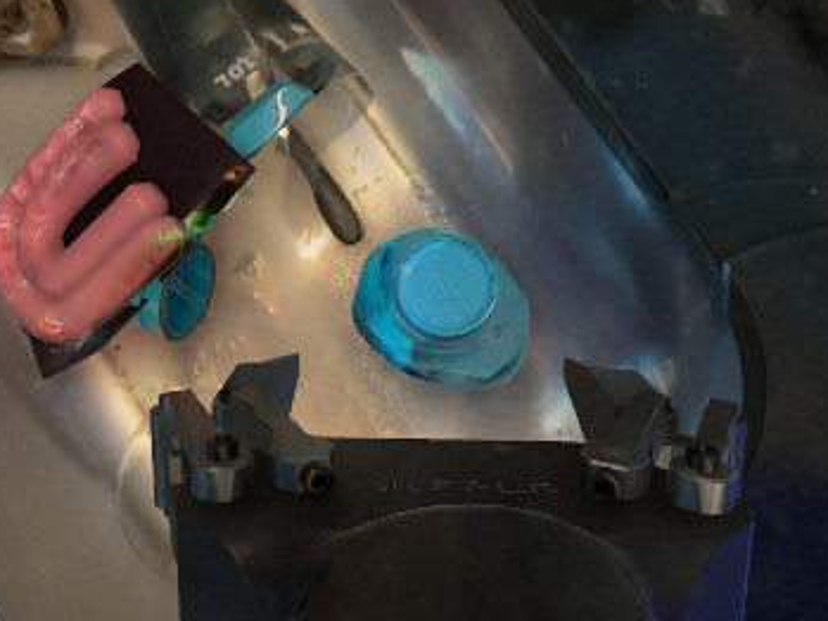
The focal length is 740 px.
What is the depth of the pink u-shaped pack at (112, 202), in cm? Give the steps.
Actual size: about 15.2 cm
Opposite edges: (9, 309), (198, 116)
Size in the image = sqrt((198 - 9)^2 + (309 - 116)^2) = 270 px
Distance = focal length * actual size / size in the image = 740 * 15.2 / 270 = 41.7 cm
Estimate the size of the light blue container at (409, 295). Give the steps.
Actual size: about 9.9 cm
Opposite edges: (355, 285), (528, 328)
Size in the image = sqrt((528 - 355)^2 + (328 - 285)^2) = 178 px
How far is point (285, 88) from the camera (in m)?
0.387
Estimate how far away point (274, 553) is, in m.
0.107
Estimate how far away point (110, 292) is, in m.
0.389
